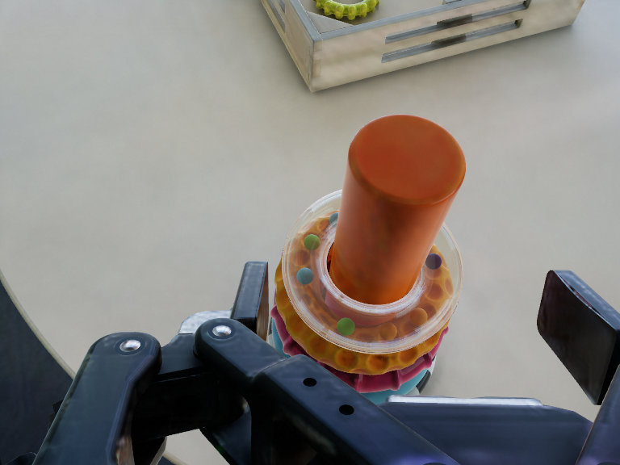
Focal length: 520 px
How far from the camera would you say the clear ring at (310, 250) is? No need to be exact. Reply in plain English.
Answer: The clear ring at (310, 250) appears at a camera distance of 9 inches.
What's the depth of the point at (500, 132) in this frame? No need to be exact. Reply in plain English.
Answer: The z-distance from the camera to the point at (500, 132) is 17 inches.
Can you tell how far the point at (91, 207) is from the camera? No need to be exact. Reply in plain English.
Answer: From the lens, the point at (91, 207) is about 15 inches away.
